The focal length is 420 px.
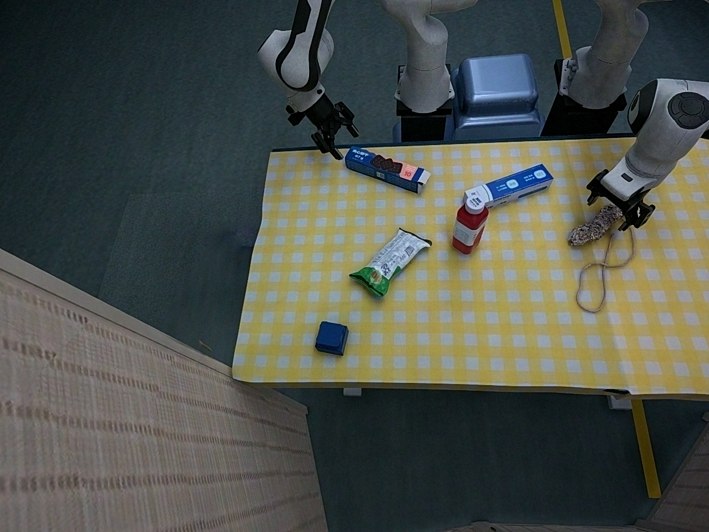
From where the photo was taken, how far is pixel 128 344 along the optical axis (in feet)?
2.105

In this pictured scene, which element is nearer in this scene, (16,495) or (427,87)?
(16,495)

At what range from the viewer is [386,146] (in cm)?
127.2

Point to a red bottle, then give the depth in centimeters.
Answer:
(468,225), 95.8 centimeters

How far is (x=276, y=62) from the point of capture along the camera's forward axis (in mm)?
915

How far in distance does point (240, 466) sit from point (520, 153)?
1.087 meters

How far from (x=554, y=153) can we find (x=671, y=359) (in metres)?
0.610

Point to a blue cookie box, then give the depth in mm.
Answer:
(361, 165), 1198 mm

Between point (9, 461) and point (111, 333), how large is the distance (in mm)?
257

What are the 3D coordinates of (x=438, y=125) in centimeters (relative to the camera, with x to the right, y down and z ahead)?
(27.0, -44.9, 133.4)

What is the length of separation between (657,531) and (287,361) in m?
1.235

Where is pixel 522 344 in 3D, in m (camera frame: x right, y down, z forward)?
(0.387, 0.181, 0.963)

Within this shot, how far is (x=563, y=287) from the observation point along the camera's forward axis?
1.013m

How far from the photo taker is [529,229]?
1.093 m

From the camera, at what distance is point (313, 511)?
4.322ft

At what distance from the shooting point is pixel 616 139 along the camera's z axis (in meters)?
1.191

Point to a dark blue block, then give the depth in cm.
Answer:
(328, 331), 96.5 cm

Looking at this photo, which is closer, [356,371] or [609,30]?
[356,371]

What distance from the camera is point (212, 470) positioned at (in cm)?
73.6

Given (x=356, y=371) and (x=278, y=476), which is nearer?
(x=356, y=371)
